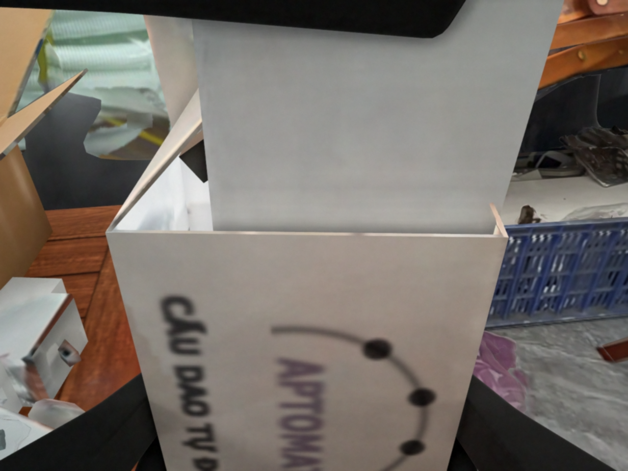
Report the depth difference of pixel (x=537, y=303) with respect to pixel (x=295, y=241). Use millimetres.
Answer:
945 mm
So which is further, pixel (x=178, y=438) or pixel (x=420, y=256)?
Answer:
pixel (x=178, y=438)
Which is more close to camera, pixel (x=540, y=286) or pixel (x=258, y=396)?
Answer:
pixel (x=258, y=396)
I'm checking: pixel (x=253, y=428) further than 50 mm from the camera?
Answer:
yes
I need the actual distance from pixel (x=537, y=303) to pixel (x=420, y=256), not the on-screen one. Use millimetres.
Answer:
1053 mm
